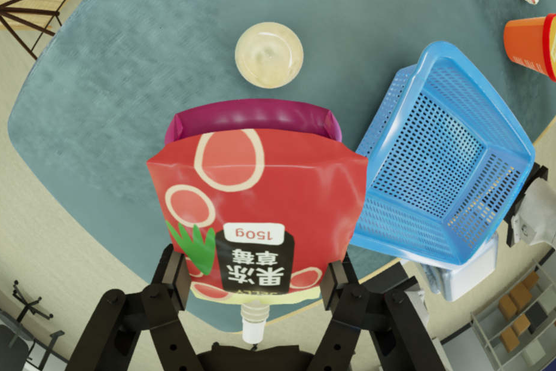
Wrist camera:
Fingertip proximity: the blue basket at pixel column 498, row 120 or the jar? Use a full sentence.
Of the jar and the blue basket, the fingertips are closer to the jar.
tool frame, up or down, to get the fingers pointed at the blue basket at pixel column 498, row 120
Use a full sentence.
To aim directly at the blue basket at pixel column 498, row 120, the end effector must shift, in its own frame, up.
